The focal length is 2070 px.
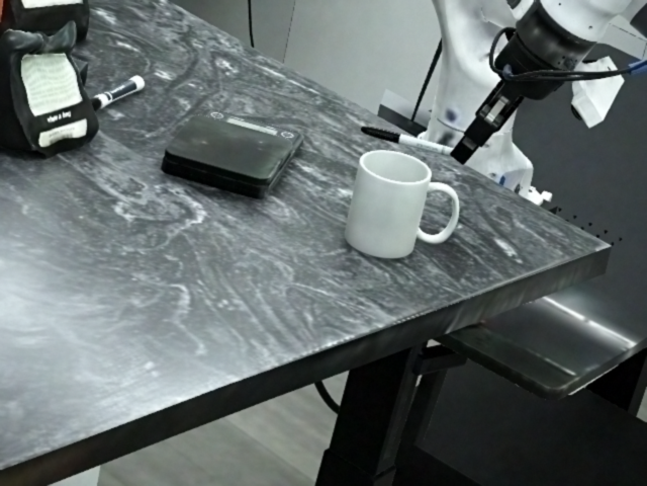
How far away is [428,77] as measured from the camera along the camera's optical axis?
117.02 inches

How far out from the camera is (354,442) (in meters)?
2.920

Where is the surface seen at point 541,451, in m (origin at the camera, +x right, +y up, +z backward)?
(0.364, -0.347, -3.462)

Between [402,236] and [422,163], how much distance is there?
0.087m

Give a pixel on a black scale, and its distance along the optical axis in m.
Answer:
[196, 146], 2.408 m

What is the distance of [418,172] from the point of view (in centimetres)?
232.6

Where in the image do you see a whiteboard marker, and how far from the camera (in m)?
[127, 88], 2.552 m

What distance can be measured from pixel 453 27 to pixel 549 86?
333 mm

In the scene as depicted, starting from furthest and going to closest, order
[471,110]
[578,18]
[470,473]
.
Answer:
[470,473]
[471,110]
[578,18]

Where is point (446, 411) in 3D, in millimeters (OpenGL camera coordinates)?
(208, -285, -3507)

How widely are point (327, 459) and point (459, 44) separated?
2.109 ft

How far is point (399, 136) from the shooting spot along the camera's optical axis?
2503 millimetres

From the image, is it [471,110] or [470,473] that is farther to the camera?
[470,473]

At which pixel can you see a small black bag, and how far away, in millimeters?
[45, 99], 2365 millimeters

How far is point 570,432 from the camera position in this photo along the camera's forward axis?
3.531 m

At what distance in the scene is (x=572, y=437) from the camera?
3.519 metres

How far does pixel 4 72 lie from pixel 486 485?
1.324m

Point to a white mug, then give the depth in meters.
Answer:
(377, 205), 2.278 meters

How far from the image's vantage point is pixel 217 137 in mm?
2441

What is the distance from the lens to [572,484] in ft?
11.133

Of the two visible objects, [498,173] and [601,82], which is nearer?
[601,82]
